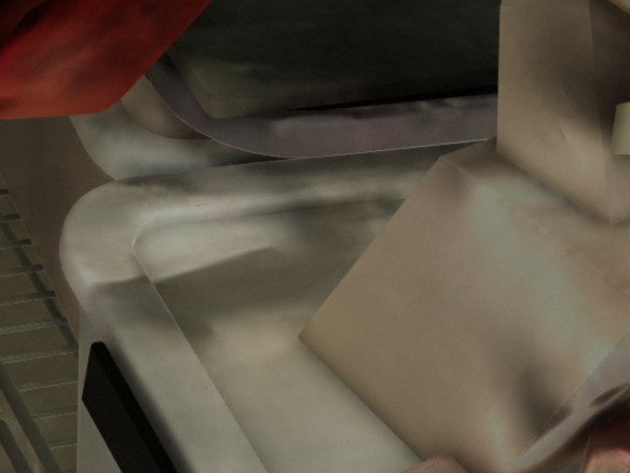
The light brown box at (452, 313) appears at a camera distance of 111 cm.
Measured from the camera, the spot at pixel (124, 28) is 118 cm away.
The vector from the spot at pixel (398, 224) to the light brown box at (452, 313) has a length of 4 cm.
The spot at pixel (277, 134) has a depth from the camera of 123 cm.
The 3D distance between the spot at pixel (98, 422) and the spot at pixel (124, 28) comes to 15 cm.
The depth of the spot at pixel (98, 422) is 116 cm.
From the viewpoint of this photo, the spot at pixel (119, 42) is 119 cm away.
